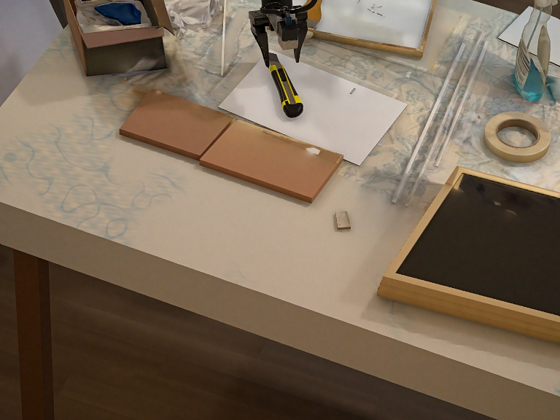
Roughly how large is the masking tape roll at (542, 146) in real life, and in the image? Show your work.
True span ≈ 12.2 cm
Edges: (484, 129), (549, 145)
Apparent span = √((549 - 484)² + (145 - 129)²) = 67 px
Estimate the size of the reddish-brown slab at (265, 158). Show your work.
True span ≈ 21.8 cm
Edges: (215, 141), (328, 179)
Apparent span = √((328 - 215)² + (179 - 141)²) = 119 px
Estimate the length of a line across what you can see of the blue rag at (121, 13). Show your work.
True span ≈ 7.7 cm
Edges: (100, 13), (141, 13)
Apparent span = 141 - 100 = 41 px
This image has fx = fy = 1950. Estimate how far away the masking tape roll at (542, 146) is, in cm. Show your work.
Distance = focal length · true span / apparent span = 1950 · 12.2 / 67 = 355.1 cm
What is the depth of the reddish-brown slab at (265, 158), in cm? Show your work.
Distance = focal length · true span / apparent span = 1950 · 21.8 / 119 = 357.2 cm
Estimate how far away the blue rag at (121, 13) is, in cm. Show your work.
Distance = focal length · true span / apparent span = 1950 · 7.7 / 41 = 366.2 cm
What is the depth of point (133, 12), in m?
3.64
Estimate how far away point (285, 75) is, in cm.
361.0
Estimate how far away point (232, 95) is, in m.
3.59
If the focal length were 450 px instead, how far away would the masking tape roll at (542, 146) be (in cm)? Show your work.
Distance = focal length · true span / apparent span = 450 · 12.2 / 67 = 81.9 cm
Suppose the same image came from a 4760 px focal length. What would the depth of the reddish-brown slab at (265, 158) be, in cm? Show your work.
Distance = focal length · true span / apparent span = 4760 · 21.8 / 119 = 872.0 cm
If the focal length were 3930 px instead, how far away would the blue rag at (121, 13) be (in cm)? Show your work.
Distance = focal length · true span / apparent span = 3930 · 7.7 / 41 = 738.1 cm
